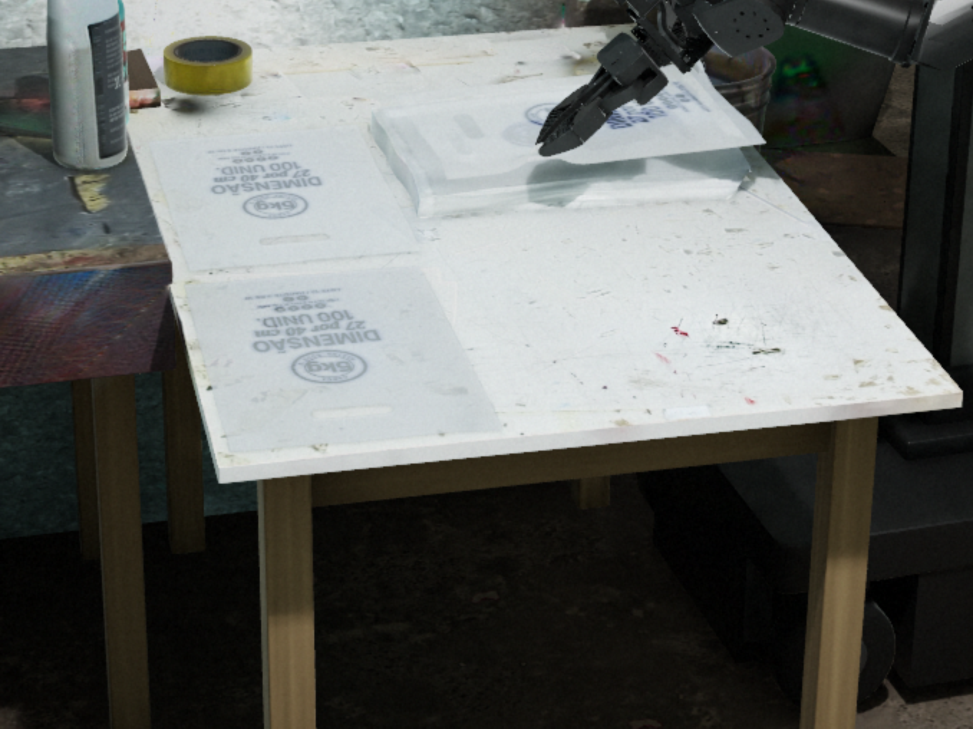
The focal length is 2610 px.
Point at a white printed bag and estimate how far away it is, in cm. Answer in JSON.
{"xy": [303, 340], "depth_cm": 283.6}
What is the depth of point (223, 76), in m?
3.514
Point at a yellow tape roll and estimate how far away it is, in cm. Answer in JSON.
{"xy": [198, 58], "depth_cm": 360.3}
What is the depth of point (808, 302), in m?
2.957
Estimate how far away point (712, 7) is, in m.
3.017
